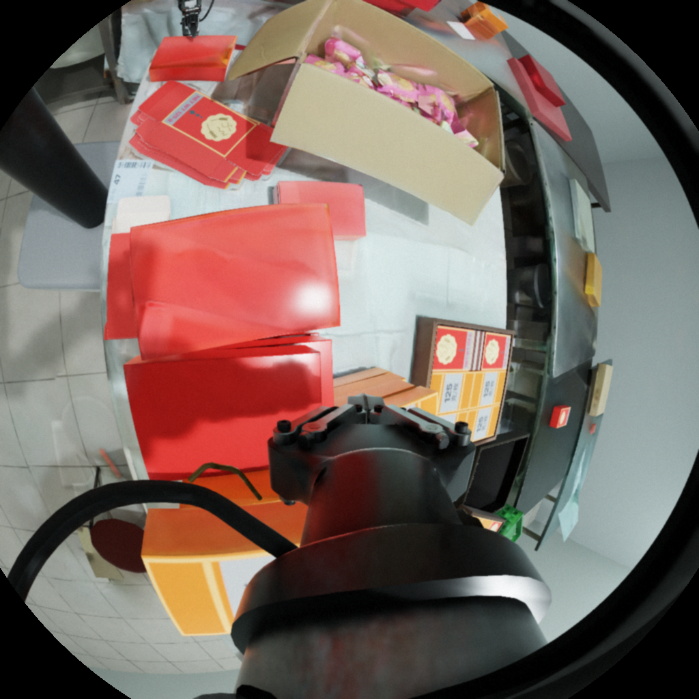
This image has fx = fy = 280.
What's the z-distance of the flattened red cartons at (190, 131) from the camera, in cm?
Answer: About 33.2cm.
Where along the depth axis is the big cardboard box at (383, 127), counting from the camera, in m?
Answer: About 0.328m.
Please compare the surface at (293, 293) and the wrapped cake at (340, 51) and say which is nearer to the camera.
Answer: The surface at (293, 293).
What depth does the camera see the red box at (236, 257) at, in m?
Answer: About 0.180m.
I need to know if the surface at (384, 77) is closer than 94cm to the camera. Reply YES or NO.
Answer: YES.
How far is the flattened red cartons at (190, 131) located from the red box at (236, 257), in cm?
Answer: About 39.7cm.
